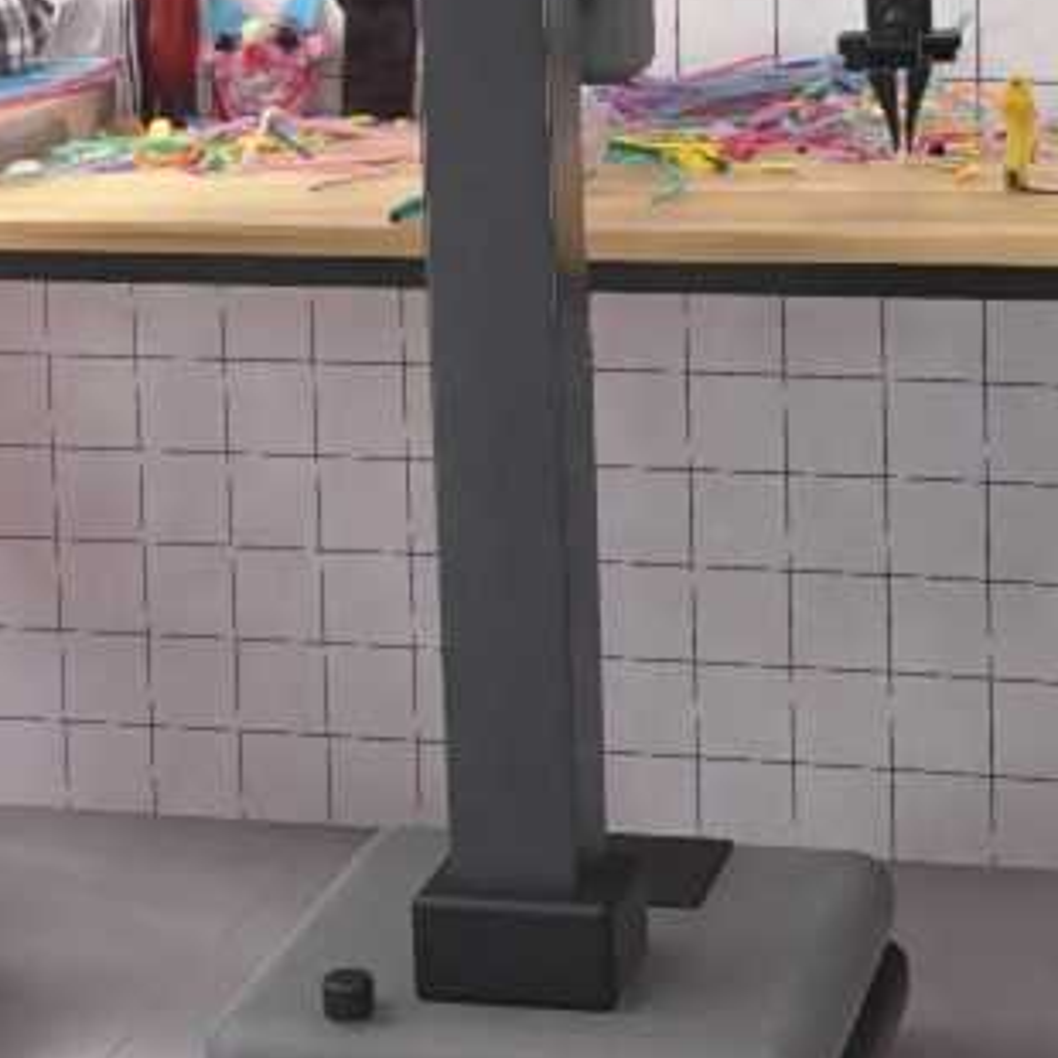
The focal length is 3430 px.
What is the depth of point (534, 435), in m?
2.563
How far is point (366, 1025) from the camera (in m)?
2.595
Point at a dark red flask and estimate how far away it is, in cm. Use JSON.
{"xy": [165, 32], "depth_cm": 349.3}
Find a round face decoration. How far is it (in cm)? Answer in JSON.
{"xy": [247, 80], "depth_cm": 346.4}
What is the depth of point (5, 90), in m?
3.359
